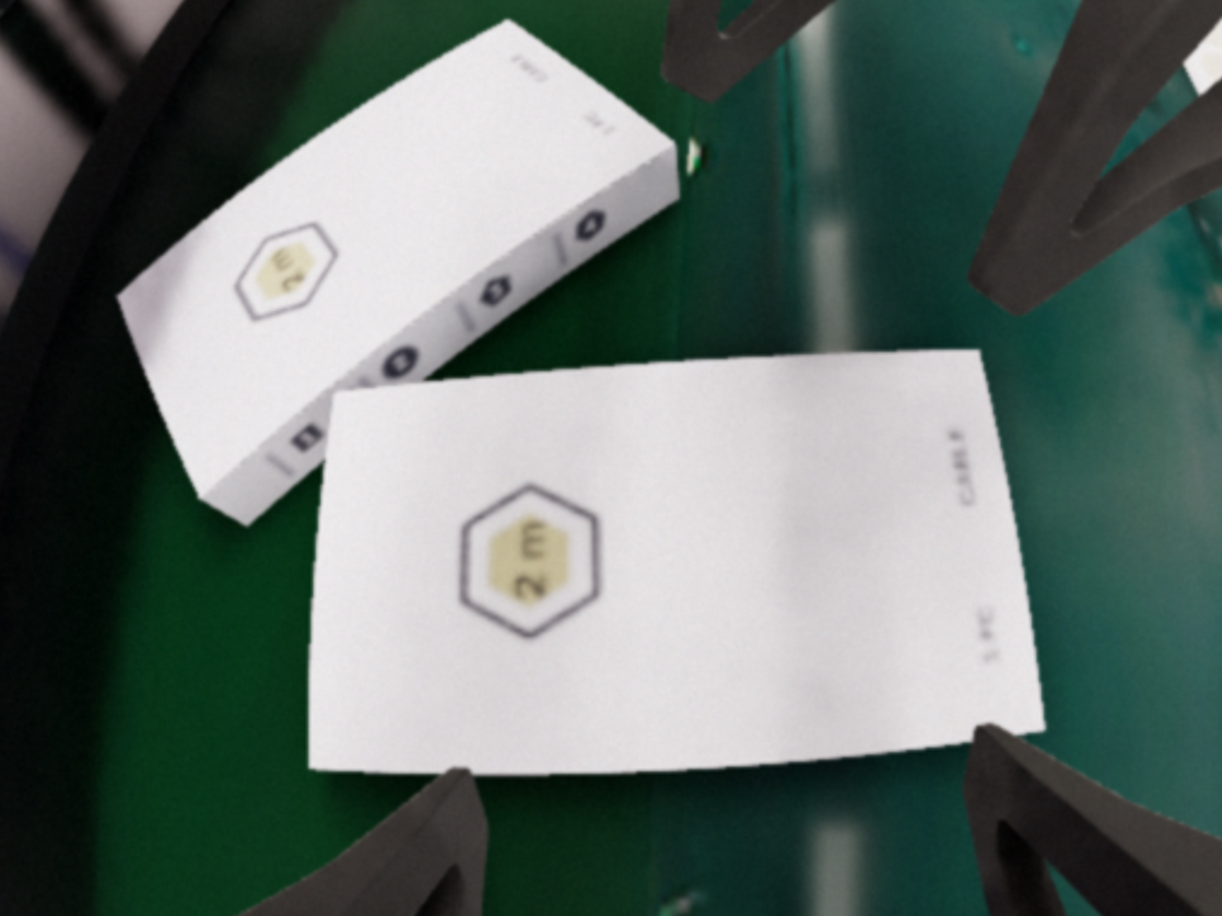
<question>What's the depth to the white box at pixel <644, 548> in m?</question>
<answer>0.20 metres</answer>
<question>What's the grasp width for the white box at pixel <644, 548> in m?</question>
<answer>0.11 metres</answer>
